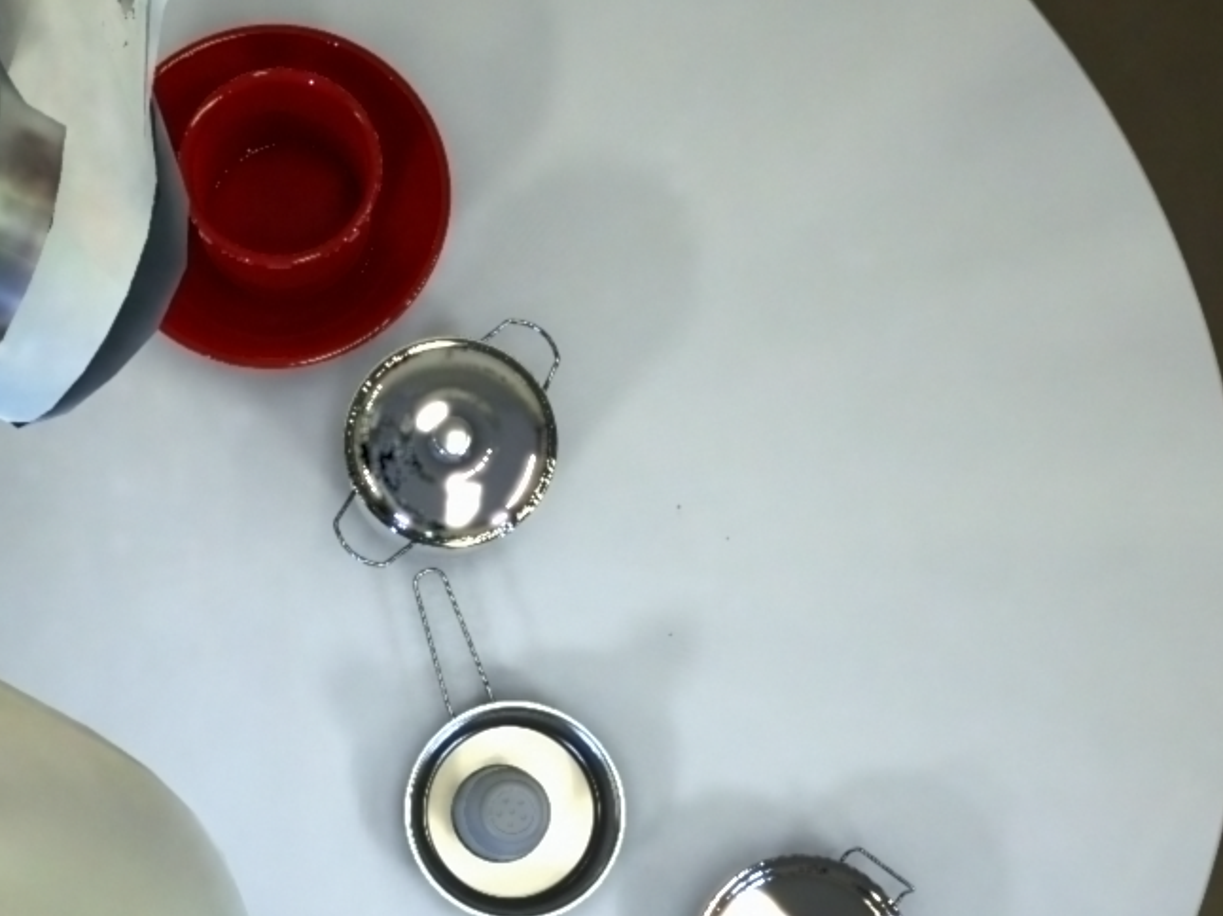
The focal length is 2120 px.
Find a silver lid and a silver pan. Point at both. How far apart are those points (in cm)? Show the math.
Silver lid: pixel (470, 436), depth ~ 92.8 cm
Silver pan: pixel (540, 894), depth ~ 98.2 cm
Offset in the image plane ~ 21.2 cm
Depth offset = 98.2 - 92.8 = 5.4 cm
Total distance = sqrt(offset in the image plane**2 + depth offset**2) = sqrt(21.2**2 + 5.4**2) = 21.9 cm
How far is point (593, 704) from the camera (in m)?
0.995
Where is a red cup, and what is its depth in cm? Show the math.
Pixel: (262, 178)
Edge pixels: (234, 77), (336, 281)
Span in pixels = sqrt((336 - 234)**2 + (281 - 77)**2) = 228 px
Real span ~ 10.8 cm
Depth = focal length * real span / span in pixels = 2120 * 10.8 / 228 = 100.4 cm
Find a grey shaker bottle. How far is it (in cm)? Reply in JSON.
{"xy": [508, 797], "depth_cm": 91.6}
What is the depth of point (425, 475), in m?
0.934
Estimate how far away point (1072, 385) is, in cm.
101.2
